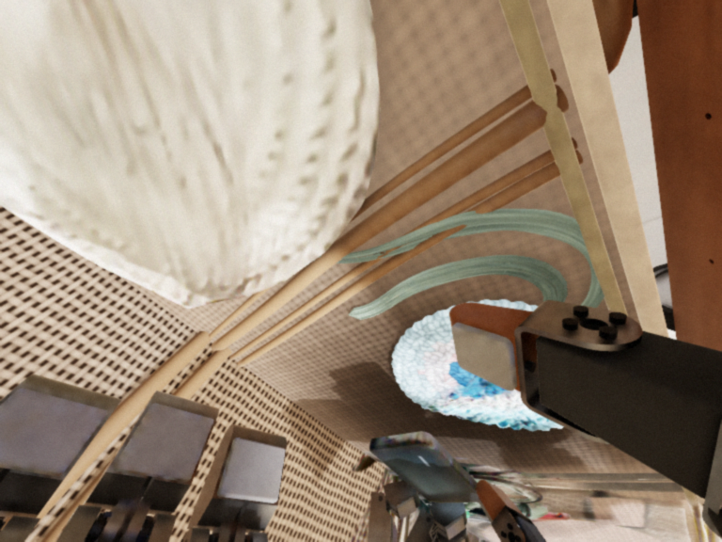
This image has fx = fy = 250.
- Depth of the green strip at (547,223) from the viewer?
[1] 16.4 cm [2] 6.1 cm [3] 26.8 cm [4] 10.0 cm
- [1] 16.4 cm
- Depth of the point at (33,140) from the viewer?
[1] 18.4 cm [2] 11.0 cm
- [1] 18.4 cm
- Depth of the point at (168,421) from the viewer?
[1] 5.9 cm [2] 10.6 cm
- [2] 10.6 cm
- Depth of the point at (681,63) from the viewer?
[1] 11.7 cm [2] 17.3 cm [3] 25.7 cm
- [2] 17.3 cm
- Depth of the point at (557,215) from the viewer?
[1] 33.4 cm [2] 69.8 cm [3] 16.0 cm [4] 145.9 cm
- [3] 16.0 cm
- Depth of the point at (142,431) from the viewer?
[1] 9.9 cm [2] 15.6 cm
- [1] 9.9 cm
